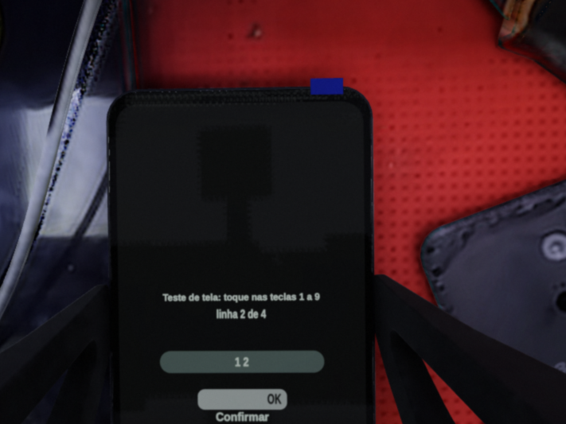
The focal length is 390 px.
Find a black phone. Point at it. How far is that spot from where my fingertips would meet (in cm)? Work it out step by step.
Where the fingertips would meet: pixel (240, 296), depth ≈ 11.3 cm
Black phone: pixel (254, 406), depth ≈ 10.9 cm
Forward = object depth - fingertip depth = 10.9 - 11.3 = -0.4 cm
Right of the fingertips ≈ 0.4 cm
Down from the fingertips ≈ 3.0 cm
Total distance = √(forward² + right² + down²) = √((-0.4)² + 0.4² + 3.0²) = 3.1 cm
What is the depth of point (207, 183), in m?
0.108
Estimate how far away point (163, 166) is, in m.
0.109
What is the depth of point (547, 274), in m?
0.122
